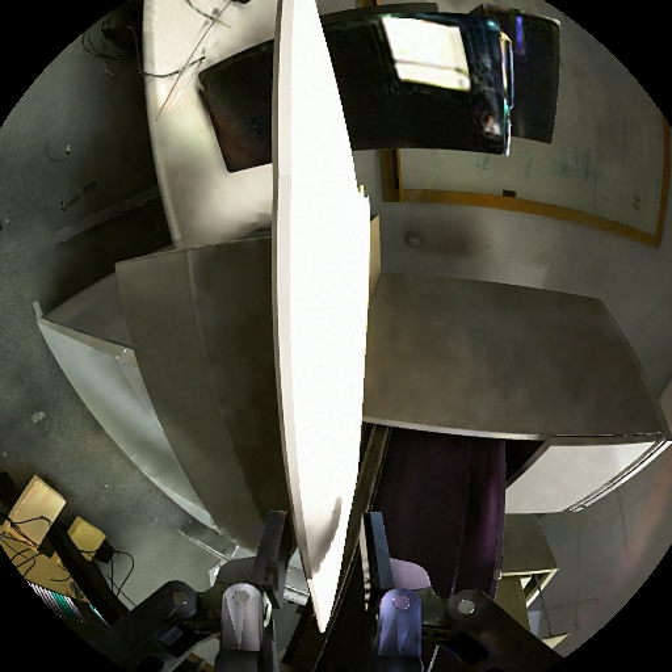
* **depth reading for the point at (439, 492):** 30 centimetres
* **farther one between the point at (211, 502) and the point at (431, 448):** the point at (431, 448)
* **camera range to the point at (402, 36):** 17 centimetres
* **range the point at (211, 502) to the point at (431, 448):** 31 centimetres
* **the point at (470, 148) z distance from camera:** 25 centimetres
* **larger camera distance the point at (502, 524) or the point at (546, 336):** the point at (546, 336)
* **the point at (402, 36)–the point at (470, 148) distance:** 17 centimetres
